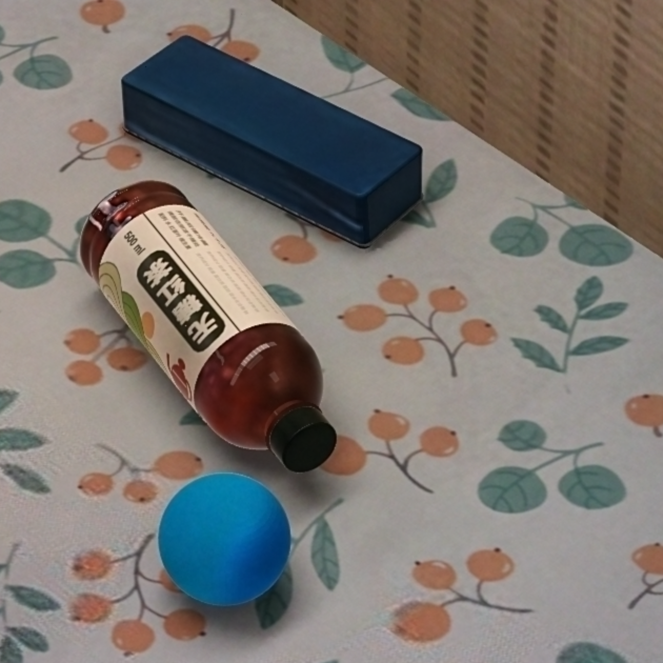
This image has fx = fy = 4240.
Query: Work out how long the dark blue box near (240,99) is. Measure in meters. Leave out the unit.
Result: 0.17
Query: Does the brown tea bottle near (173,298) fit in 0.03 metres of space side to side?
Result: no
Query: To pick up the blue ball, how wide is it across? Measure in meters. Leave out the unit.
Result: 0.06
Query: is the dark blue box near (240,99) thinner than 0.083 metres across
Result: yes
